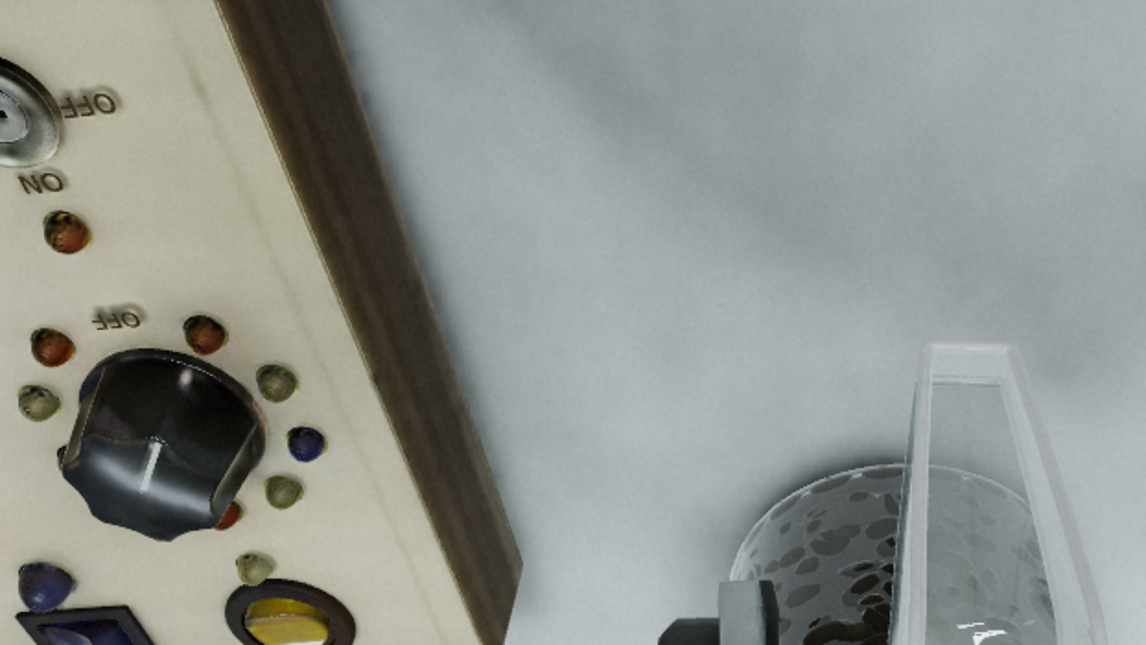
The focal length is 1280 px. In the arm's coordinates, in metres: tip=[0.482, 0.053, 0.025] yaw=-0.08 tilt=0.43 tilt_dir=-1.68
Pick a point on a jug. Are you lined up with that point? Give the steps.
Jug: pixel (988, 500)
Going straight down, the gripper lands at: (963, 526)
Error right in the image ~ 0.004 m
Error up in the image ~ 0.002 m
Image right, in the arm's axes = (cos(yaw), sin(yaw)) = (cos(-0.08), sin(-0.08)) = (0.997, -0.080)
Image up, in the arm's axes = (-sin(yaw), cos(yaw)) = (0.080, 0.997)
Move = error right * image right + error up * image up = 0.004 * (0.997, -0.080) + 0.002 * (0.080, 0.997) = (0.004, 0.002) m
Target = tip + move = (0.482, 0.053) + (0.004, 0.002) = (0.486, 0.055) m
Length of the move = sqrt(0.004**2 + 0.002**2) = 0.004 m
Lined up (within 0.02 m)? 0.004 < 0.02, so yes
